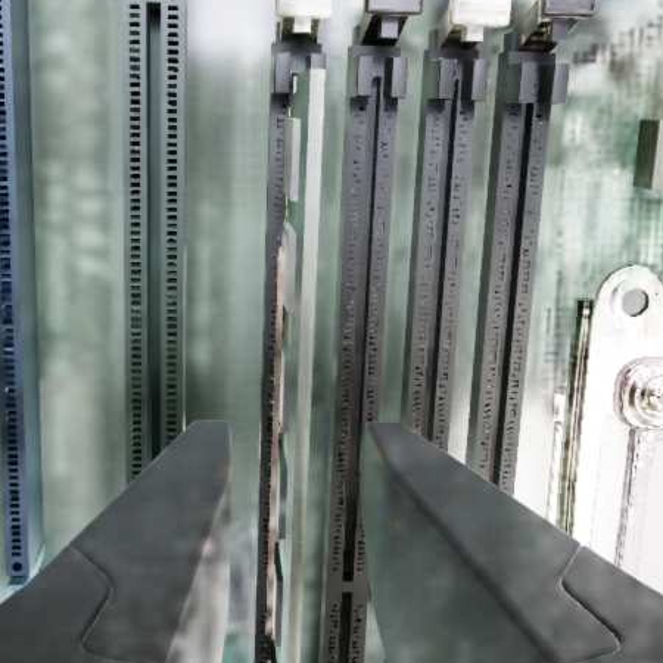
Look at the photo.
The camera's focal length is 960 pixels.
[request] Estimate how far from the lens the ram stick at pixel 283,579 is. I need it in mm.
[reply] about 121 millimeters
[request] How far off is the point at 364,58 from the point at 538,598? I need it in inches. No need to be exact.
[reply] about 3 inches
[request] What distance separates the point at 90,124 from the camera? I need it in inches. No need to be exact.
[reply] about 5 inches
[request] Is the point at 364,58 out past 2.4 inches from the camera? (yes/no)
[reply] yes
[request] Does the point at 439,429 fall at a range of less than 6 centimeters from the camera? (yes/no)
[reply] no
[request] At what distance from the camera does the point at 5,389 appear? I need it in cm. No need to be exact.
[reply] about 12 centimeters
